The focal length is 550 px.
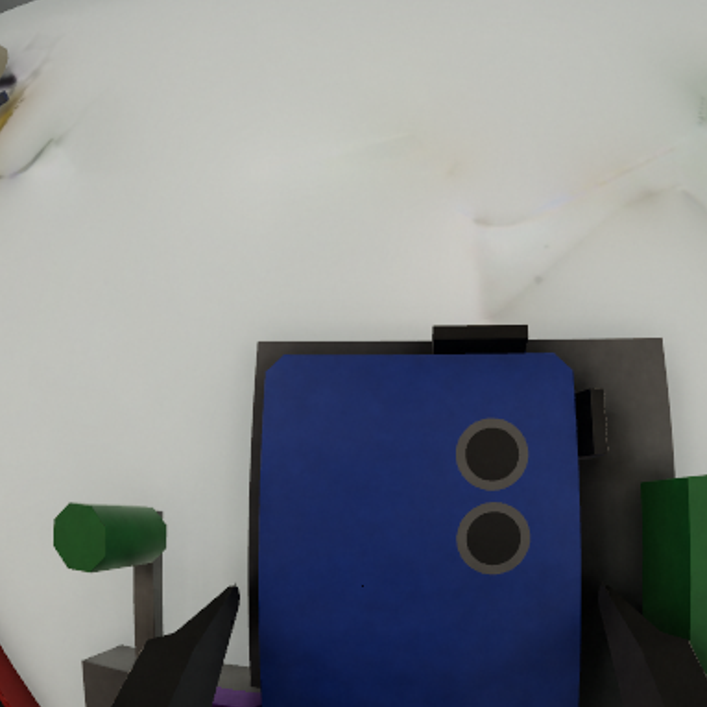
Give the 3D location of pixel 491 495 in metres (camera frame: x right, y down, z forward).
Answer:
(0.035, 0.037, 0.135)

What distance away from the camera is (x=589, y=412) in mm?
136

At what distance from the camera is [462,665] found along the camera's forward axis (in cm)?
12.5

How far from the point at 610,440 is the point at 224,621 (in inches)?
4.73

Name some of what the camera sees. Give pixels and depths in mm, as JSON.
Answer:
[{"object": "blue phone cover", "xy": [423, 482], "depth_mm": 138}]

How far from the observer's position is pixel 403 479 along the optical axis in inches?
5.49

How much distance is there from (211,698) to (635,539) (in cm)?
12.4

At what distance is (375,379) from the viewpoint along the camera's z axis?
147 millimetres

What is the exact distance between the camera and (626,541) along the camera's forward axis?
141 mm

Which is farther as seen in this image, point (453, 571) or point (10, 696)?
point (10, 696)

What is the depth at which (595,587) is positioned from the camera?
13.9 cm

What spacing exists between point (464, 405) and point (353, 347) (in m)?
0.041

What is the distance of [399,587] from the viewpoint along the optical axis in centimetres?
13.2

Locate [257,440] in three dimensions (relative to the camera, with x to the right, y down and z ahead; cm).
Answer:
(-2.9, 2.6, 16.3)

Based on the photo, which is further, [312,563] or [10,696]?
[10,696]

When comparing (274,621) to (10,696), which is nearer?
(274,621)

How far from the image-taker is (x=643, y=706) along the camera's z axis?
0.093m

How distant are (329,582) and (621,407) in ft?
0.321
